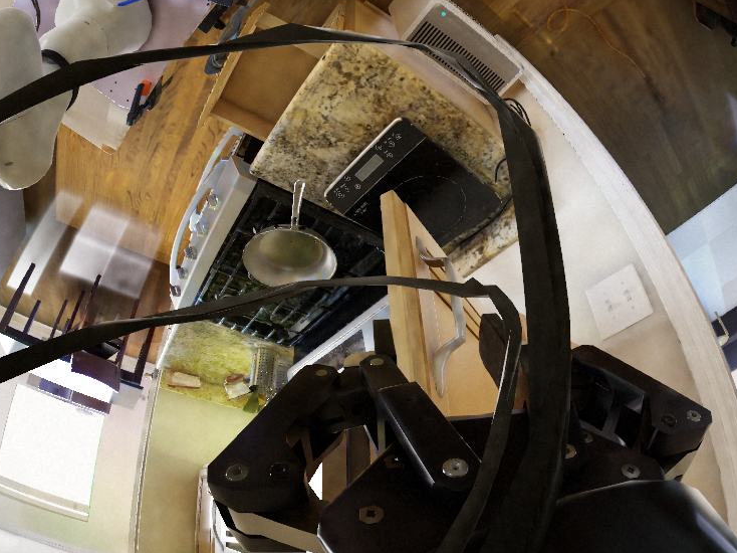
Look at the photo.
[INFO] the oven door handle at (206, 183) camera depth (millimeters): 981
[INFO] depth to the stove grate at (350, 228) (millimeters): 1023
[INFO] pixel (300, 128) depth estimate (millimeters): 790
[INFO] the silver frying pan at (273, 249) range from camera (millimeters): 1062
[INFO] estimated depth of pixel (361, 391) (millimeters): 118
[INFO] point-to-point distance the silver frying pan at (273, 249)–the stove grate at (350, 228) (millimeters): 235
